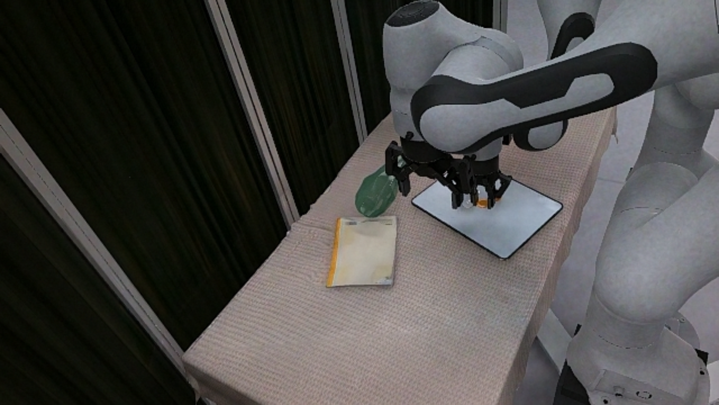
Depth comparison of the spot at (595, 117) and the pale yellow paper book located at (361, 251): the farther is the spot at (595, 117).
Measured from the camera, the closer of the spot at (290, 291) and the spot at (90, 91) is the spot at (90, 91).
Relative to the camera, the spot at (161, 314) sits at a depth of 1.24 metres.
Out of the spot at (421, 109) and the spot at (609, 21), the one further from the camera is the spot at (421, 109).
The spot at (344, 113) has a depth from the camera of 1.93 metres.
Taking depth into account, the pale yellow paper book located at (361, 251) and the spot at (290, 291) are 0.19 metres apart.
